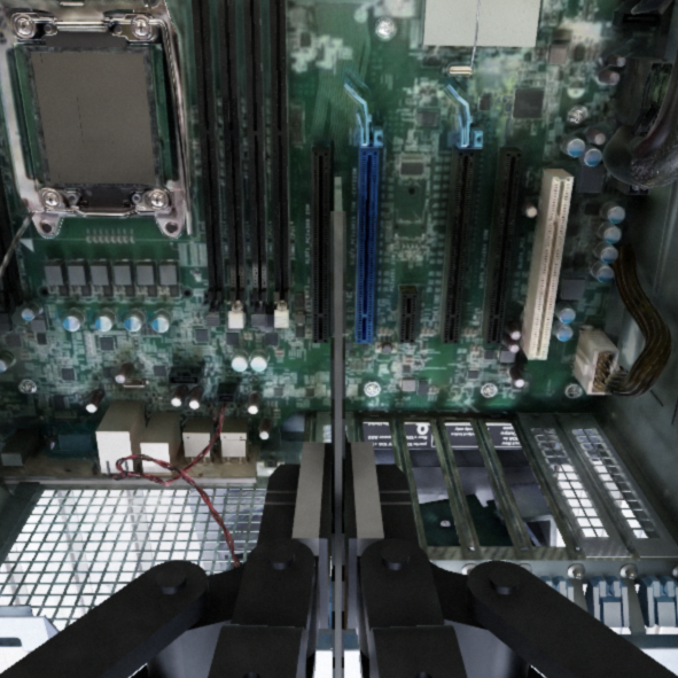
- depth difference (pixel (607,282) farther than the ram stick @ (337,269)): 0.22m.
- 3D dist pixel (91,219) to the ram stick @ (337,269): 0.23m.
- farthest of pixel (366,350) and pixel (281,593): Pixel (366,350).
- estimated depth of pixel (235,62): 0.30m.
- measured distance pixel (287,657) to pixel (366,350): 0.26m.
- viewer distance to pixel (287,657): 0.10m.
